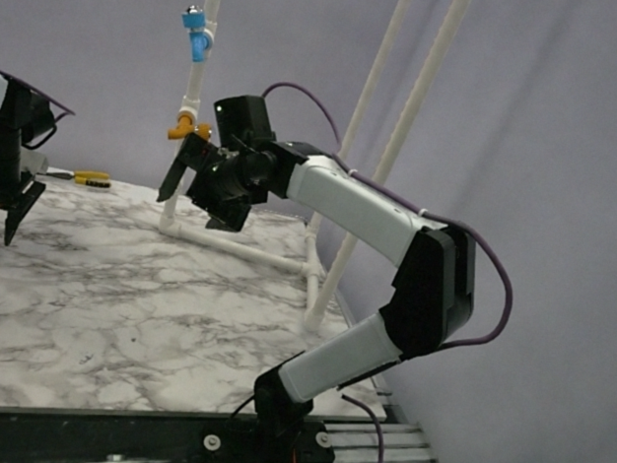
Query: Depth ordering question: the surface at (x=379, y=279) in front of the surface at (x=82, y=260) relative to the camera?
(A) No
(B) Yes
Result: A
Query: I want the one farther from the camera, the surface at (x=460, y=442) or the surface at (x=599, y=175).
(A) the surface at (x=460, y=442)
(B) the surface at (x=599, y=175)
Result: A
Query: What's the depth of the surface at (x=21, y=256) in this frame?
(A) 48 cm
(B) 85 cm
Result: B
